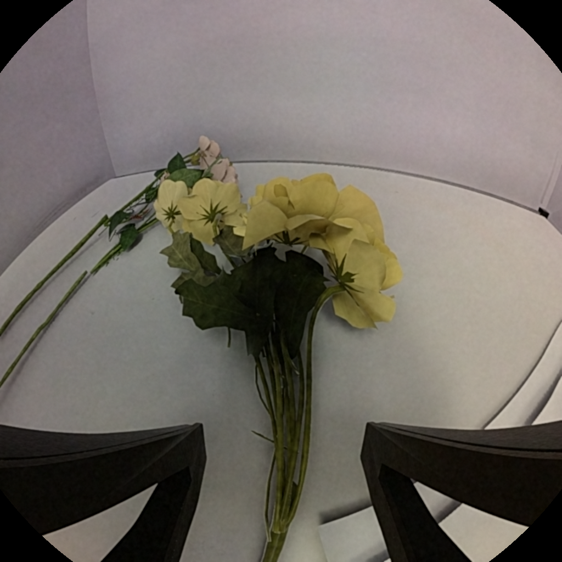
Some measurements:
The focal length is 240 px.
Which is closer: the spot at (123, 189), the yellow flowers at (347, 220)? the yellow flowers at (347, 220)
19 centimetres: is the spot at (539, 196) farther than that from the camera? yes
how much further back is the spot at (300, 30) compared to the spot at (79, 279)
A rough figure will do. around 6 centimetres
